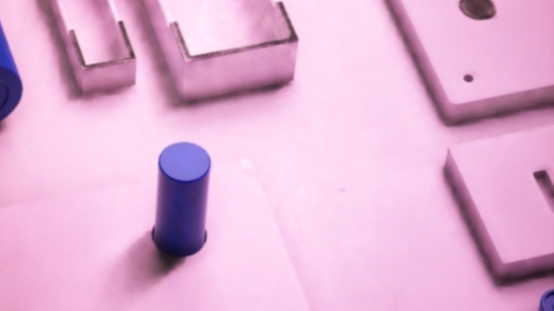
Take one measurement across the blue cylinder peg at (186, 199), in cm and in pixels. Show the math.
Real size ≈ 1.5 cm
Edge pixels: (156, 197), (207, 201)
Size in the image = √((207 − 156)² + (201 − 197)²) = 51 px
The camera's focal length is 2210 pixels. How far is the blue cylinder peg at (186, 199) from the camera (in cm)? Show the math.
Distance = focal length × real size ÷ size in the image = 2210 × 1.5 ÷ 51 = 65.0 cm
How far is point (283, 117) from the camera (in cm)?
73.3
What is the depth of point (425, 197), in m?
0.72
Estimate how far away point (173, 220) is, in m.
0.67
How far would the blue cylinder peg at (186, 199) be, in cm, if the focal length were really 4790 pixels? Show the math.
Distance = focal length × real size ÷ size in the image = 4790 × 1.5 ÷ 51 = 140.9 cm
